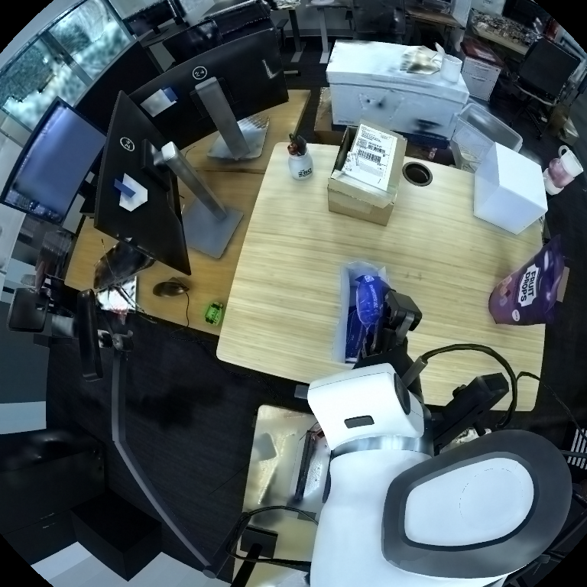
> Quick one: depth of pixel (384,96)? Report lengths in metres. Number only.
0.690
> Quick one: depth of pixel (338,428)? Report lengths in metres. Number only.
0.174
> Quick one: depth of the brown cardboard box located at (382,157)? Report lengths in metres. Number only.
0.548
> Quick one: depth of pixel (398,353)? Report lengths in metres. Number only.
0.232
